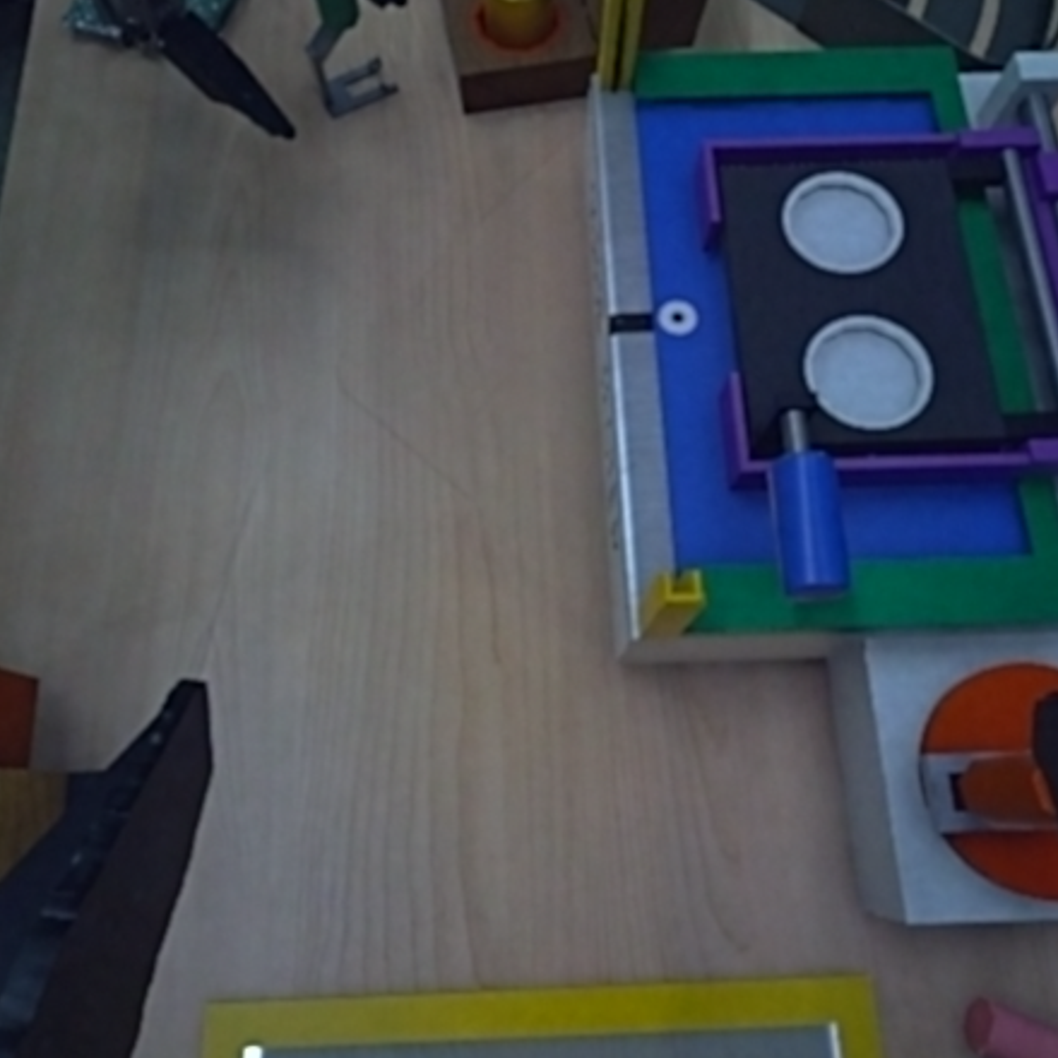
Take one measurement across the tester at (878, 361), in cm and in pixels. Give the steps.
True size ≈ 36.7 cm
Edge pixels: (833, 50), (960, 923)
Apparent size = √((960 - 833)² + (923 - 50)²) = 882 px
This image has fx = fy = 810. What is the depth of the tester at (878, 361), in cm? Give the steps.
Distance = focal length × true size / apparent size = 810 × 36.7 / 882 = 33.7 cm
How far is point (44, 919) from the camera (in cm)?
6.5
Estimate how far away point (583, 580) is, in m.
0.365
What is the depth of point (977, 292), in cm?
33.2
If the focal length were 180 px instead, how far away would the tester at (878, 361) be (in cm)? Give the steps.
Distance = focal length × true size / apparent size = 180 × 36.7 / 882 = 7.5 cm
